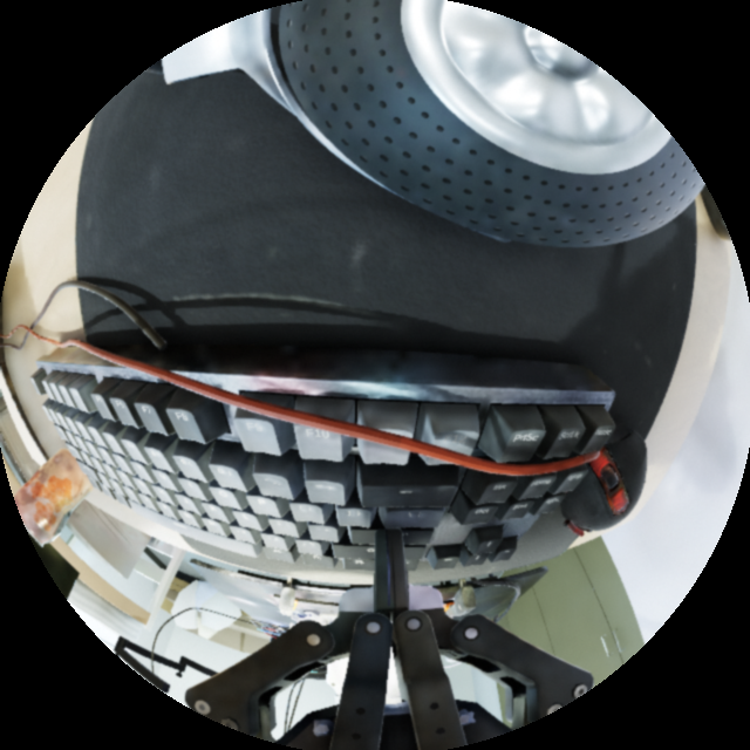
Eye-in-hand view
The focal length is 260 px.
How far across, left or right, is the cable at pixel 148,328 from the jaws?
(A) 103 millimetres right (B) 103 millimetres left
B
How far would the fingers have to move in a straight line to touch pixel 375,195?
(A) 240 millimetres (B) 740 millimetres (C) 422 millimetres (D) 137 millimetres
D
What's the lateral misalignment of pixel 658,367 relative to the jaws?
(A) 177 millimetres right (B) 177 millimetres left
A
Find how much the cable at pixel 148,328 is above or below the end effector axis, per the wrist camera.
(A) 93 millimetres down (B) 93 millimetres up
B
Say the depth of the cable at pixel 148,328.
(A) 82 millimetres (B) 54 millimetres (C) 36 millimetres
A
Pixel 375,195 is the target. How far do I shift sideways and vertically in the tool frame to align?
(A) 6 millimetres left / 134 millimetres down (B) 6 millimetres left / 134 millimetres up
B
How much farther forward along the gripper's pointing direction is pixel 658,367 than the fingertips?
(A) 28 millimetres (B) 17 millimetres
A
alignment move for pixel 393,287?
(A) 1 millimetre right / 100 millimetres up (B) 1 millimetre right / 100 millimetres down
A
